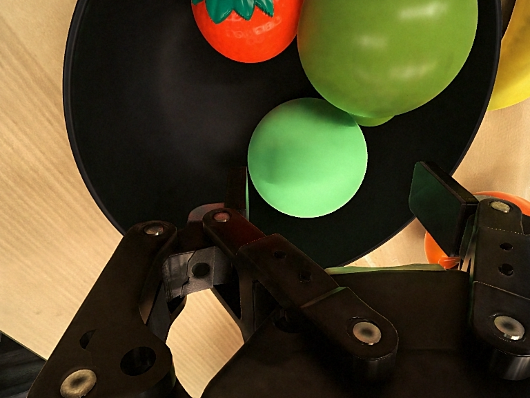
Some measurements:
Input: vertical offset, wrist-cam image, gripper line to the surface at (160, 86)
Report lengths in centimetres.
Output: About 3.4 centimeters up.
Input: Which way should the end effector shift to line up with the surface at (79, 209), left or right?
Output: Going by the photo, left.
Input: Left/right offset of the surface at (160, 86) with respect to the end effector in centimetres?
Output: 7.4 centimeters left.
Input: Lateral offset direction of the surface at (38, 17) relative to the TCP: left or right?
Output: Looks like left.
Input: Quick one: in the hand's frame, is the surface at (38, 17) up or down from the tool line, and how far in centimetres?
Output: Nudge it 6.3 centimeters up.
